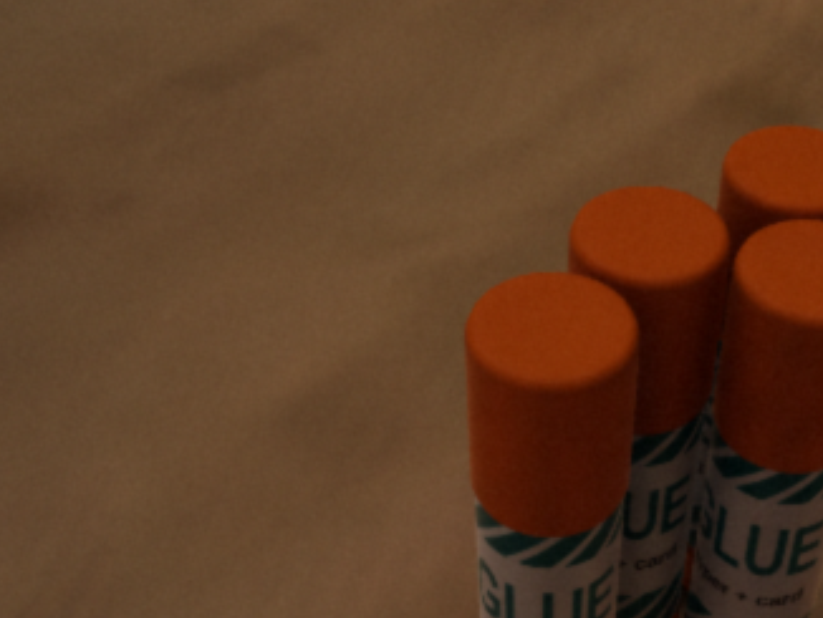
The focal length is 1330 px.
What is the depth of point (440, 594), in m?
0.22
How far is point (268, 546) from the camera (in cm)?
22.7
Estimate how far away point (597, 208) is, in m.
0.16
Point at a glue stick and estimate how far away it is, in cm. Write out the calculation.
Position in the image: (753, 599)
Opposite edges: (694, 563), (820, 586)
Span in the image = sqrt((820 - 694)^2 + (586 - 563)^2) = 128 px
Actual span ≈ 1.8 cm
Depth = focal length * actual span / span in the image = 1330 * 1.8 / 128 = 18.7 cm
